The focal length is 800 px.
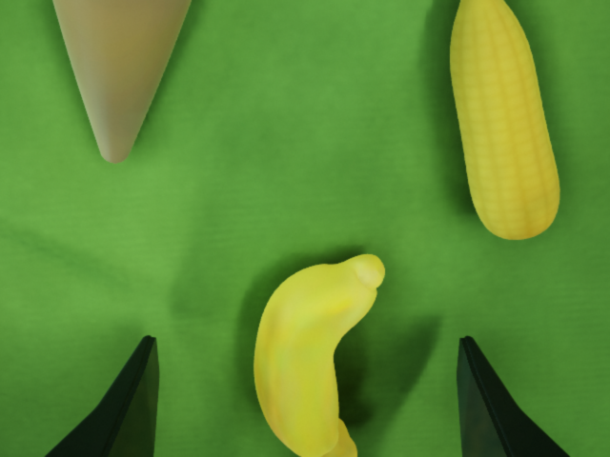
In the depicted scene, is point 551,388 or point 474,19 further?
point 551,388

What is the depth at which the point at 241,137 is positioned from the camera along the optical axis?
0.173 metres

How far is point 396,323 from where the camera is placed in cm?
20.1

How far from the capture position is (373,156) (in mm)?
176

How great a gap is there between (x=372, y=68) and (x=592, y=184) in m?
0.058

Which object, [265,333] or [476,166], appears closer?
[476,166]

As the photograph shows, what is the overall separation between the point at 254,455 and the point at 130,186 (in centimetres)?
9.1

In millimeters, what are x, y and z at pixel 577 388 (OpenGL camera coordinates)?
(73, -43, -214)

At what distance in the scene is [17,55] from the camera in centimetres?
16.3

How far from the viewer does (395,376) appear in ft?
0.692

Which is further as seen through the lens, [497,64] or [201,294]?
[201,294]

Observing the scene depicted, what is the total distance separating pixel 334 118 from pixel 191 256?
48mm

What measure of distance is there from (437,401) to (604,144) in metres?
0.082

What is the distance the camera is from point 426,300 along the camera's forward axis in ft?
0.648

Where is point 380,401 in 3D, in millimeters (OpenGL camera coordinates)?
(20, -46, -216)

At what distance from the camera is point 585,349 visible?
207 millimetres

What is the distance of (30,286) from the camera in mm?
194

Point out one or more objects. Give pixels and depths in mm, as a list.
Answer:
- yellow corn (500, 124): 153 mm
- yellow banana (297, 330): 177 mm
